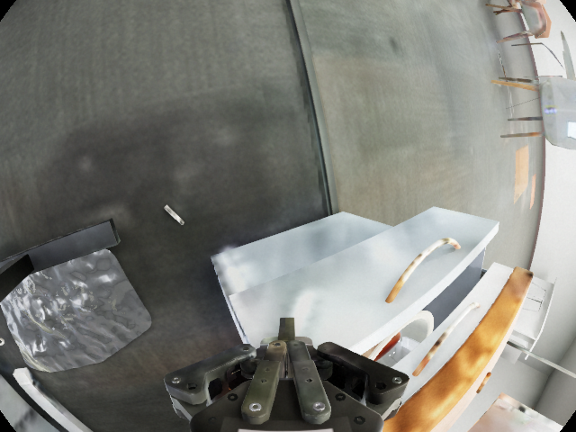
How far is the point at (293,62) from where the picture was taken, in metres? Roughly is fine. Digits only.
0.56
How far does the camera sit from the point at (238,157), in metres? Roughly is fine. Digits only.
0.56
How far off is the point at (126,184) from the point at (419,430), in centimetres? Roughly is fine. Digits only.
63
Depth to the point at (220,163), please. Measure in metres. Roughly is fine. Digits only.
0.55
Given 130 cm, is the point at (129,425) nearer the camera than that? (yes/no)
Yes.
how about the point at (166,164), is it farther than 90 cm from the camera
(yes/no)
No.
